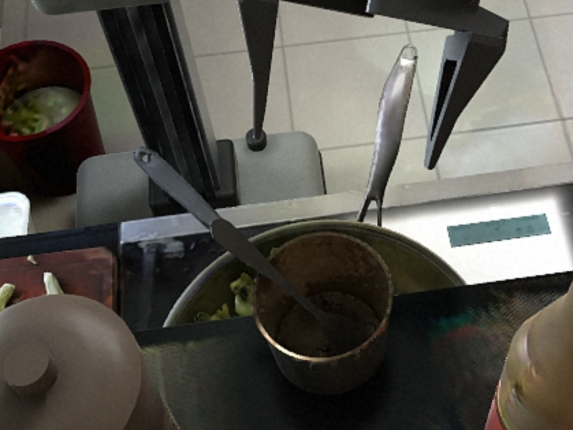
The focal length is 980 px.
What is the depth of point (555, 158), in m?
2.16
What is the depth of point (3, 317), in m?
0.42
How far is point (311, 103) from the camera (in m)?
2.23
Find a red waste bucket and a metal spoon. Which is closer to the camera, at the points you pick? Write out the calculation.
Red waste bucket: at (2, 78), depth: about 199.2 cm
Metal spoon: at (342, 332), depth: about 57.8 cm
Depths: 57.8 < 199.2
Closer: metal spoon
